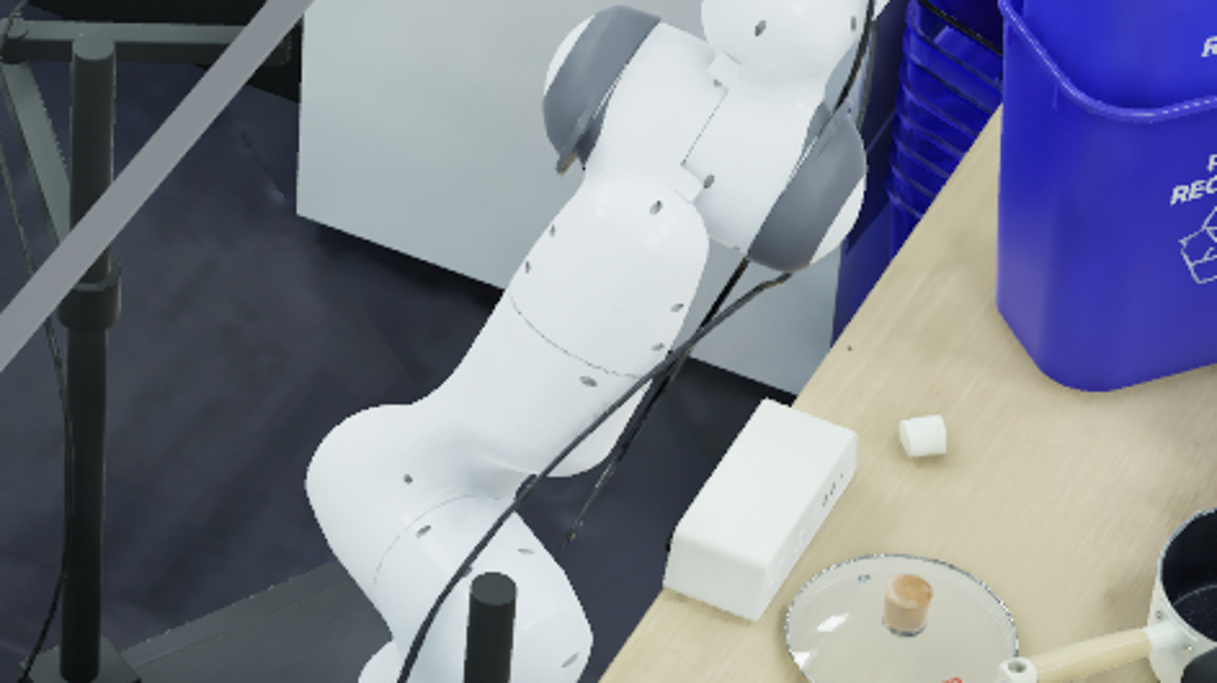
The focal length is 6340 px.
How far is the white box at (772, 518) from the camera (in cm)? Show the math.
True size ~ 9.2 cm
Edges: (710, 477), (809, 543)
Apparent size = sqrt((809 - 710)**2 + (543 - 477)**2) = 119 px
Distance = focal length * true size / apparent size = 6340 * 9.2 / 119 = 490.2 cm
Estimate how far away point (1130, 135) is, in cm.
464.5
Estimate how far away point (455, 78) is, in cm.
584.7
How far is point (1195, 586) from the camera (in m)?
4.673
